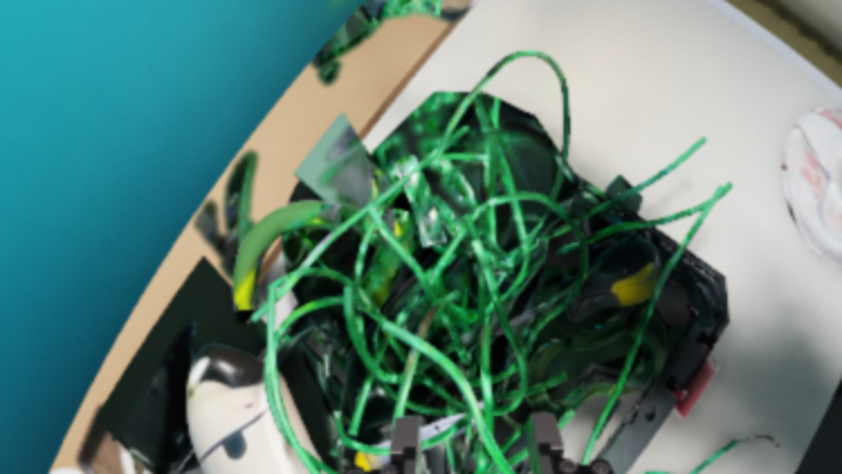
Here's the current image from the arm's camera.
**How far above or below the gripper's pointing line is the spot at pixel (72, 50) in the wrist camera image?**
13.8 cm up in the tool frame.

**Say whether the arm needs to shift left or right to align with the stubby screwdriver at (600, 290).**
Going by the photo, right.

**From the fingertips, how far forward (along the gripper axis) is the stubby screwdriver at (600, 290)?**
10.5 cm more.

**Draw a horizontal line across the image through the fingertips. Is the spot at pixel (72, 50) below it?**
No.

